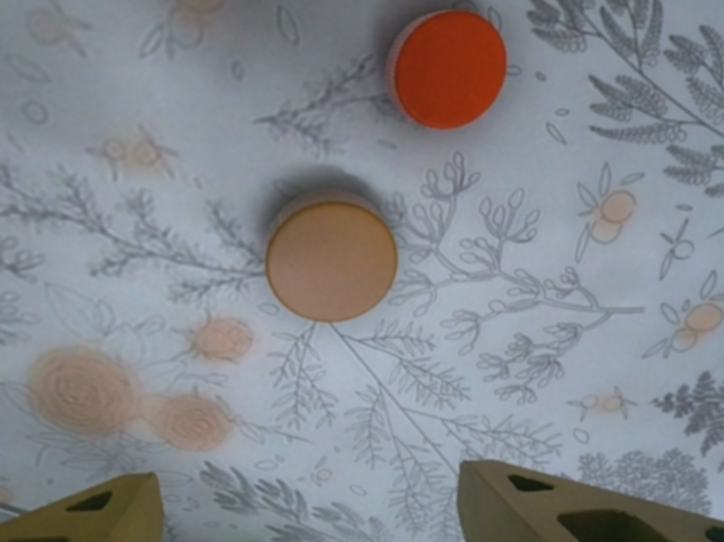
**Question:** Horizontal and vertical move so the jaws point at the surface at [446, 118]? Use m. No need to be exact. Leave out the unit. Positive means right and down.
**Answer:** [0.04, -0.06]

**Question:** gripper axis vs the surface at [301, 482]: inside 0.05 meters? Reply YES or NO.
**Answer:** NO

**Question:** How deep is the surface at [446, 118] relative to the fingertips, in the gripper's pointing direction? Use m. No need to be exact. Leave out the unit.
**Answer:** 0.06

**Question:** Tell me whether the jaws would still fall short of the surface at [301, 482] once pushed 0.04 meters along their axis. Reply YES or NO.
**Answer:** YES

